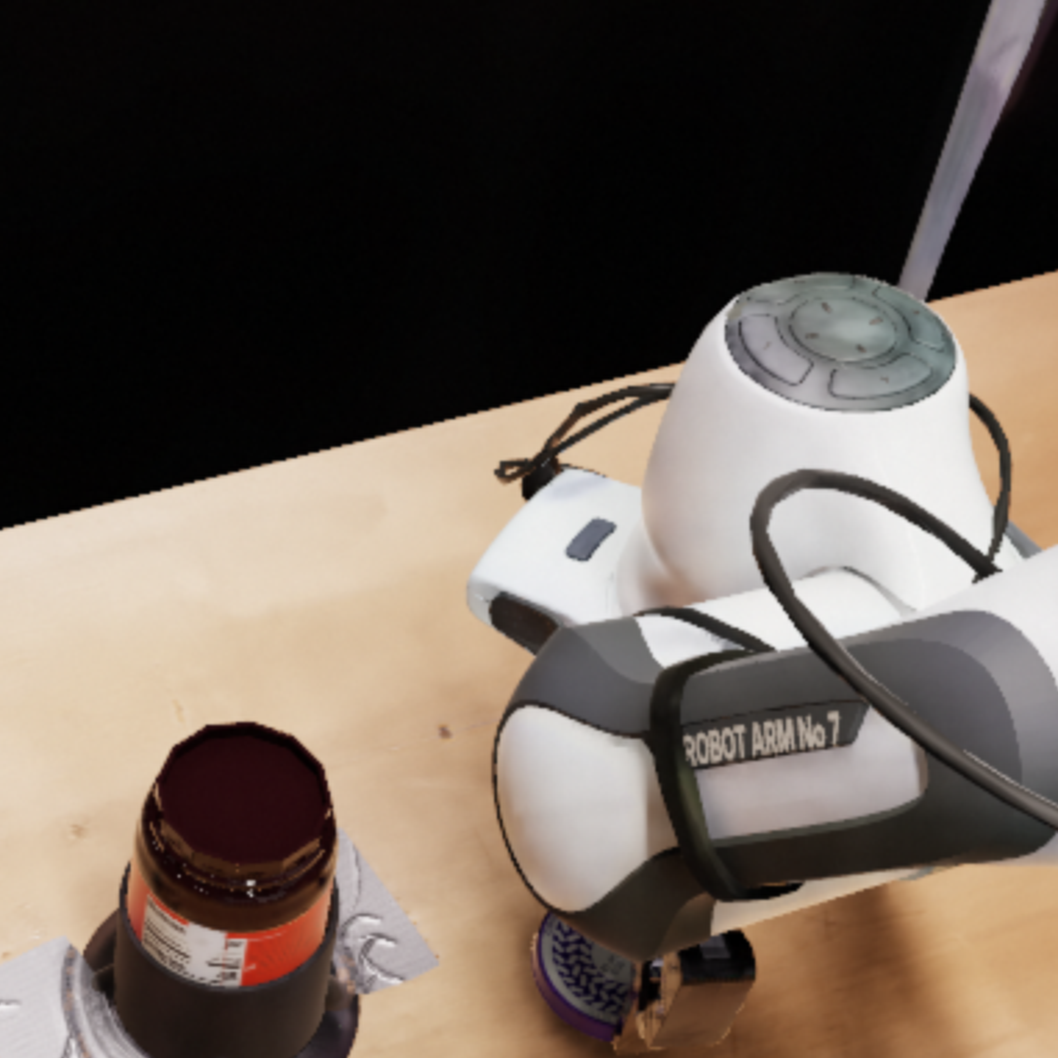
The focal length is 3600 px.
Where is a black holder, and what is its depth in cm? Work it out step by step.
Position in the image: (231, 1056)
Endpoints: (92, 987), (360, 1009)
Span in pixels = sqrt((360 - 92)^2 + (1009 - 987)^2) = 269 px
Physical span ≈ 10.0 cm
Depth = focal length * physical span / span in pixels = 3600 * 10.0 / 269 = 133.8 cm
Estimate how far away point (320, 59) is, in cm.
170.7
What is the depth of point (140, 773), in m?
1.390
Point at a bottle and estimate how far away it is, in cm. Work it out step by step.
Position in the image: (226, 878)
Endpoints: (220, 985), (249, 722)
Span in pixels = sqrt((249 - 220)^2 + (985 - 722)^2) = 265 px
Physical span ≈ 9.3 cm
Depth = focal length * physical span / span in pixels = 3600 * 9.3 / 265 = 126.3 cm
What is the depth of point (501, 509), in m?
1.489
